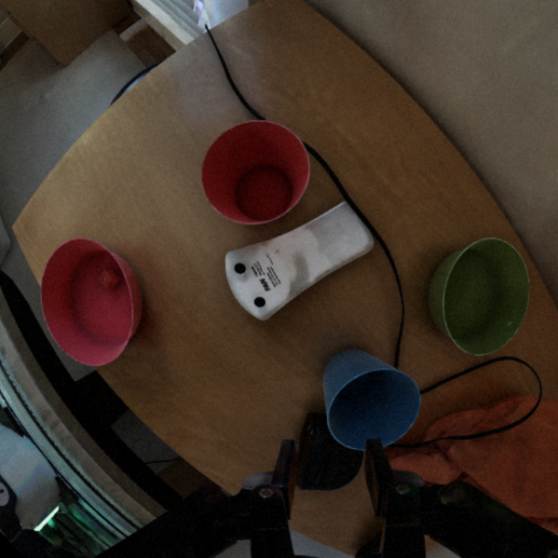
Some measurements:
<question>Can you tell how far the white handheld gadget at x=261, y=271 is from the camera?</question>
<answer>9.3 inches, roughly.</answer>
<question>What's the grasp width for the red cup at x=262, y=155?</question>
<answer>Around 3.1 inches across.</answer>
